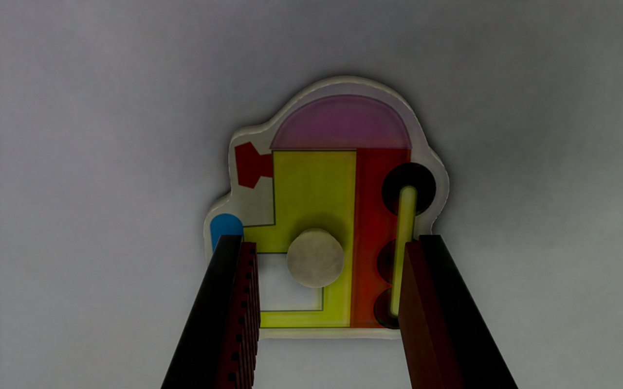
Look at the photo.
* **the surface at x=617, y=295 range from camera:** 14.5 centimetres
* **measured depth of the surface at x=32, y=159:** 12.4 centimetres
* **the surface at x=520, y=302 distance from lens:** 14.5 centimetres
